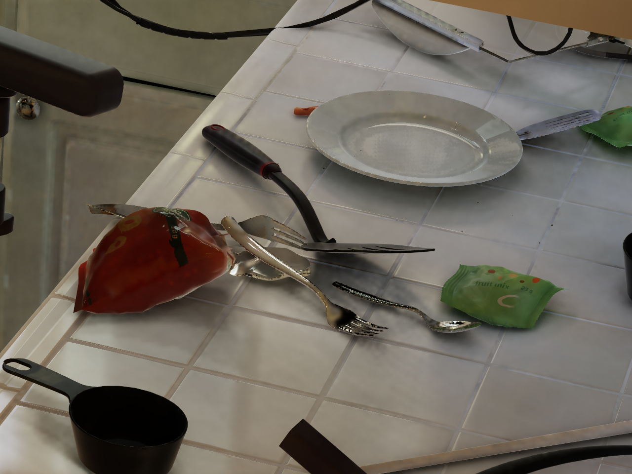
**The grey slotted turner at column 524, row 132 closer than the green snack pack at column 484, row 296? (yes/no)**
No

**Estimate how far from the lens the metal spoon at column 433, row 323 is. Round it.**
~2.0 m

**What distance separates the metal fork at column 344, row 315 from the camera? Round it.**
~2.0 m

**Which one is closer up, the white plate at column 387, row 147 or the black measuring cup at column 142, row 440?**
The black measuring cup

